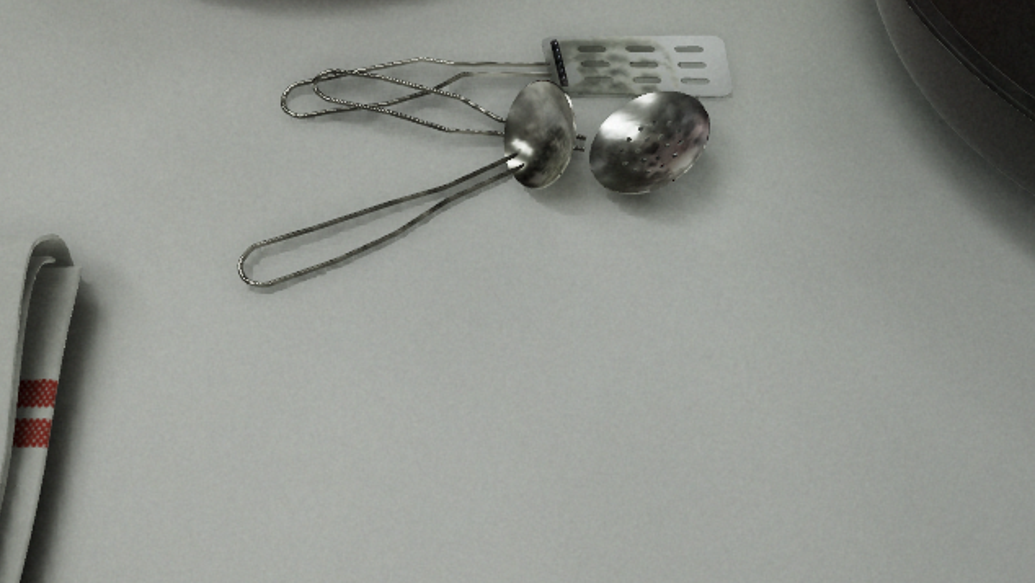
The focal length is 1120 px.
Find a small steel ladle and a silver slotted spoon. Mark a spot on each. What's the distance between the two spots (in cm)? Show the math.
Small steel ladle: pixel (537, 155), depth ~ 41.1 cm
Silver slotted spoon: pixel (696, 139), depth ~ 39.8 cm
Offset in the image plane ~ 5.6 cm
Depth offset = 41.1 - 39.8 = 1.3 cm
Total distance = sqrt(offset in the image plane**2 + depth offset**2) = sqrt(5.6**2 + 1.3**2) = 5.7 cm
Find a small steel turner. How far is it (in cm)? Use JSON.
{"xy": [565, 75], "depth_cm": 43.3}
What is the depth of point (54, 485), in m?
0.349
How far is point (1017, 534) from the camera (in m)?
0.344
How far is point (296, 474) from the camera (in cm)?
35.2
